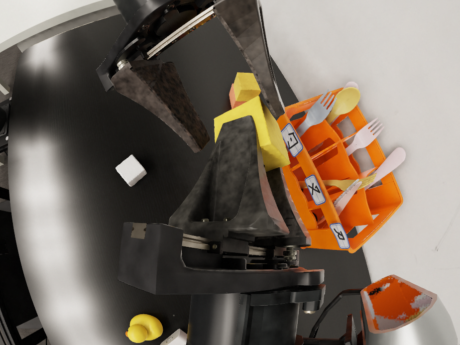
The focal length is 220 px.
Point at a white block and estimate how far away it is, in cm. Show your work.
Location: (130, 170)
Edge pixels: (123, 161), (139, 180)
Apparent size = sqrt((139 - 123)**2 + (180 - 161)**2) = 25 px
Actual size ~ 3.8 cm
Depth = focal length * actual size / apparent size = 220 * 3.8 / 25 = 33.4 cm
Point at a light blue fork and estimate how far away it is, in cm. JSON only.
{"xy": [319, 110], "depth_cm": 27.3}
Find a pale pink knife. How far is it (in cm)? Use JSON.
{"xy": [397, 154], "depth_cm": 22.1}
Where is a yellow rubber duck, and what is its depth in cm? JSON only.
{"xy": [149, 326], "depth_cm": 23.6}
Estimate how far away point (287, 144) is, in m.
0.267
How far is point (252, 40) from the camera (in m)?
0.103
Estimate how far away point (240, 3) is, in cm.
9.1
